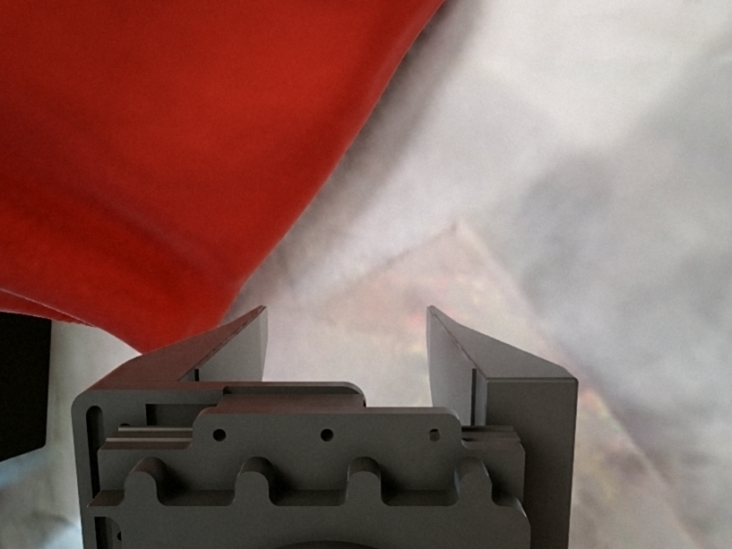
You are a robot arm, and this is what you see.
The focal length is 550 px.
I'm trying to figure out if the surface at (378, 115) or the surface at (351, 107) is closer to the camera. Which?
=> the surface at (351, 107)
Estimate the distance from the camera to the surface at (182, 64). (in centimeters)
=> ~23.1 cm
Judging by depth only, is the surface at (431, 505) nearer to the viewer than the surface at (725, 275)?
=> yes
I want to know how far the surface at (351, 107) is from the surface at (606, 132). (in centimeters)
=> ~12.3 cm
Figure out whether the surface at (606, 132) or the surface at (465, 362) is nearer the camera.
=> the surface at (465, 362)
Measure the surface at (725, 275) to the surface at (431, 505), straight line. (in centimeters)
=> ~21.0 cm
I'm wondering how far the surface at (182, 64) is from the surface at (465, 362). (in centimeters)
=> ~17.7 cm
